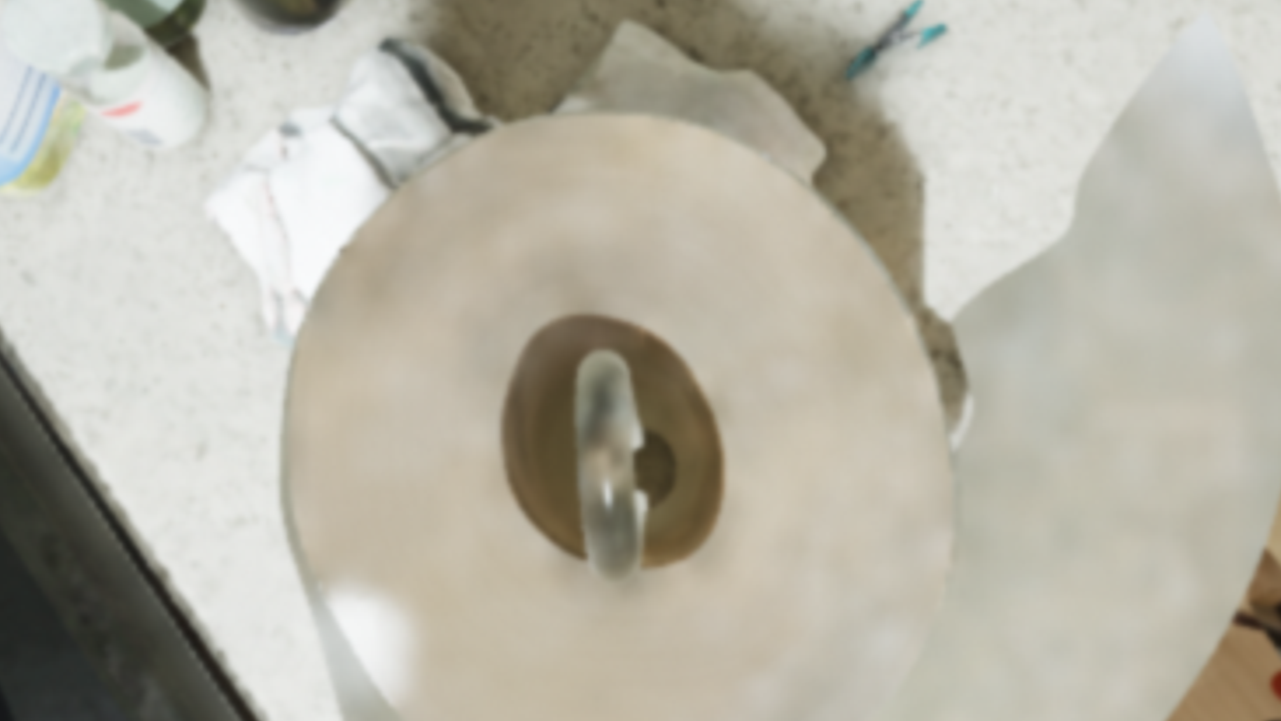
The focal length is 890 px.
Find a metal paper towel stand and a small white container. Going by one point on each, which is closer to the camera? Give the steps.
Metal paper towel stand: pixel (596, 397), depth ~ 13.7 cm
Small white container: pixel (152, 92), depth ~ 41.5 cm
Comparison: 13.7 < 41.5
Answer: metal paper towel stand
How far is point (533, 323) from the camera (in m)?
0.16
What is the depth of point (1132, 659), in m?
0.18
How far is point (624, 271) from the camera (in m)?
0.16
